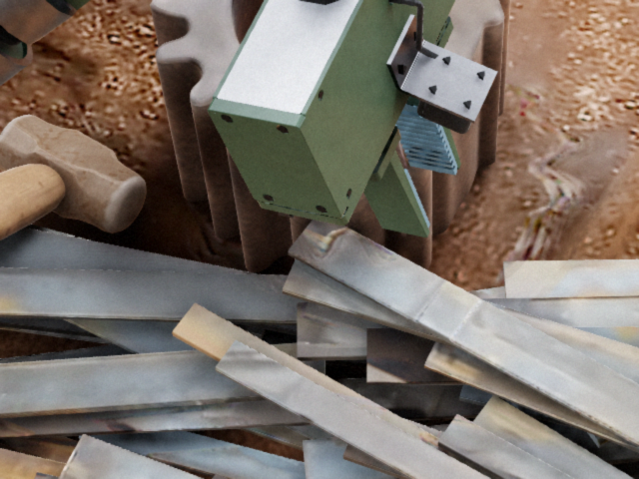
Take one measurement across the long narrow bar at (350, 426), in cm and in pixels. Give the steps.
True size ≈ 2.1 cm
Edges: (342, 442), (361, 408)
Size in the image = √((361 − 342)² + (442 − 408)²) = 39 px
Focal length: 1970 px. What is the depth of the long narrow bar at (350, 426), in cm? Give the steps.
Depth = focal length × true size ÷ size in the image = 1970 × 2.1 ÷ 39 = 106.1 cm
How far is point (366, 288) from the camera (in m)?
1.040
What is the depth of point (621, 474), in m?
1.001
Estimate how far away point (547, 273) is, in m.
1.081
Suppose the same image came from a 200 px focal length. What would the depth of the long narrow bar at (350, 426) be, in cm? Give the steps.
Depth = focal length × true size ÷ size in the image = 200 × 2.1 ÷ 39 = 10.8 cm
